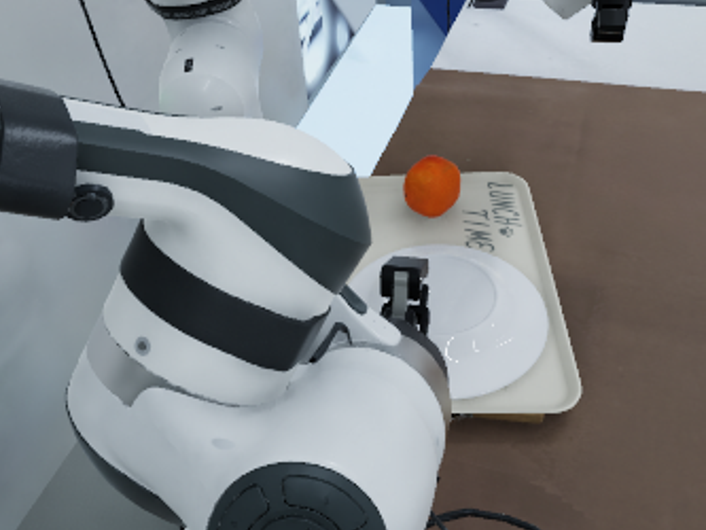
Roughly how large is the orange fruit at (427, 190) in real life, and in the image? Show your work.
Actual span: about 7.3 cm
Edge pixels: (411, 207), (453, 165)
Span in pixels = sqrt((453 - 411)^2 + (207 - 165)^2) = 59 px
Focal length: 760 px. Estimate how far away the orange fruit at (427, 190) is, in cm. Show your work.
Depth = focal length * actual span / span in pixels = 760 * 7.3 / 59 = 94.0 cm
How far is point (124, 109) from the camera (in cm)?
31.6
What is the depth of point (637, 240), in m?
0.918
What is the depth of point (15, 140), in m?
0.252
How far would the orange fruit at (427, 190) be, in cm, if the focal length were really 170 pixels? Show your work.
Depth = focal length * actual span / span in pixels = 170 * 7.3 / 59 = 21.0 cm
